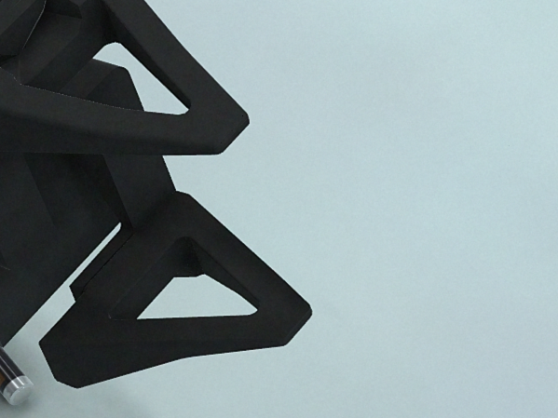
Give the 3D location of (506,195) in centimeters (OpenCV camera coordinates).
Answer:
(8.3, -0.5, 104.2)

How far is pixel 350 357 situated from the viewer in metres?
1.00

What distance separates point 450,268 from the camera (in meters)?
1.02

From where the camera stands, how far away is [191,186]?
1039 mm

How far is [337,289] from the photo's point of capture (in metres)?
1.01

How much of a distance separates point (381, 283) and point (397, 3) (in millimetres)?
130

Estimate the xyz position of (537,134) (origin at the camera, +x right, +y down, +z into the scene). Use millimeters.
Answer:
(96, -28, 1059)

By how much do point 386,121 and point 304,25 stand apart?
0.178 feet

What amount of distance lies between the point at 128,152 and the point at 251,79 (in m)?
0.31

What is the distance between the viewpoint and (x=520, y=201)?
104.0 centimetres

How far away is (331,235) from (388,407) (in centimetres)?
7.5

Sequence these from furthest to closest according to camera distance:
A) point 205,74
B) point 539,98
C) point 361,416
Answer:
point 539,98
point 361,416
point 205,74

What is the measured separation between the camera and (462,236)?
1.03 meters

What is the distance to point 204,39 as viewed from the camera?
3.541 ft

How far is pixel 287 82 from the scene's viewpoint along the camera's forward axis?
1.07 metres

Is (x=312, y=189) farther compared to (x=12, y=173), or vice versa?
(x=312, y=189)

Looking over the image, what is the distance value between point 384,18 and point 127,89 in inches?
10.78

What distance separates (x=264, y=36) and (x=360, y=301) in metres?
0.12

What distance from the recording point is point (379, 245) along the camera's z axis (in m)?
1.03

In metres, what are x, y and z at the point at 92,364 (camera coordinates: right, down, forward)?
(-0.053, 0.045, 0.824)

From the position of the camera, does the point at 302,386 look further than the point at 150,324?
Yes

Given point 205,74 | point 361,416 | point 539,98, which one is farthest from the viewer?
point 539,98

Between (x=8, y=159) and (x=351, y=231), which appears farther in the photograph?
(x=351, y=231)
